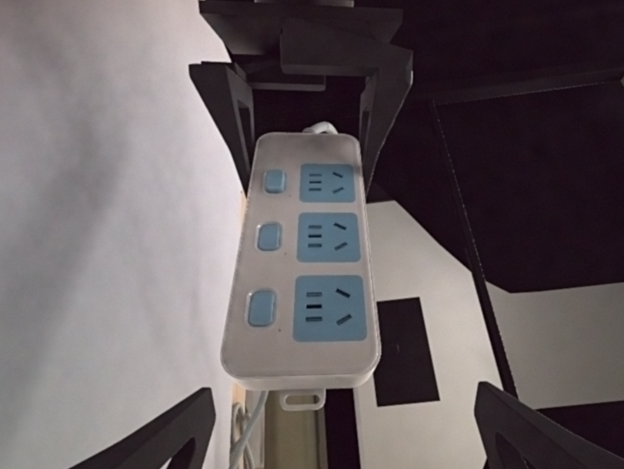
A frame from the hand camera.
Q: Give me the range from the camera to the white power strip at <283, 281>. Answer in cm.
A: About 16.1 centimetres from the camera.
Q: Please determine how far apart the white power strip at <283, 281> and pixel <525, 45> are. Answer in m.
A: Somewhere around 1.920 metres.
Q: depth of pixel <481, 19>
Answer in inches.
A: It's about 53.4 inches away.
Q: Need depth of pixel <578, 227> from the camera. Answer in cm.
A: 117.8 centimetres or so.
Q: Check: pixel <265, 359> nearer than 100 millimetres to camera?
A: no
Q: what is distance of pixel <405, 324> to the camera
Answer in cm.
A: That's 168.7 centimetres.
